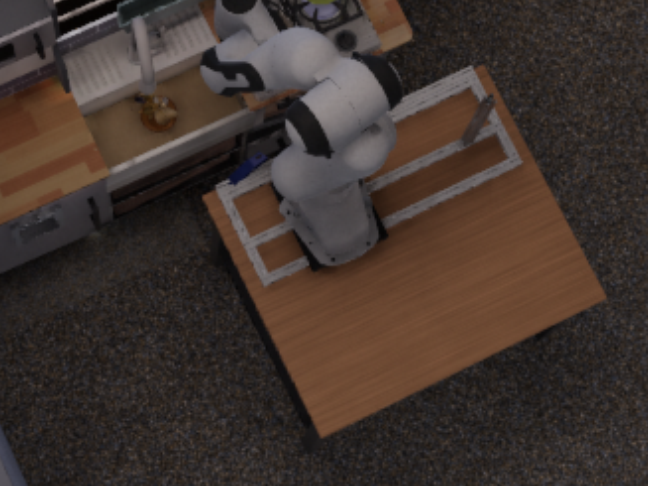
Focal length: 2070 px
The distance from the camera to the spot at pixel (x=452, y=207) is 14 ft.
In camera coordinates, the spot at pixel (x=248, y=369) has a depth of 16 ft.
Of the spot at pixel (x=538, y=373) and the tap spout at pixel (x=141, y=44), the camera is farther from the spot at pixel (x=538, y=373).
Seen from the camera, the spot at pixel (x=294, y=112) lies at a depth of 12 ft.
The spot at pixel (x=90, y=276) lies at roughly 16 ft from the camera.
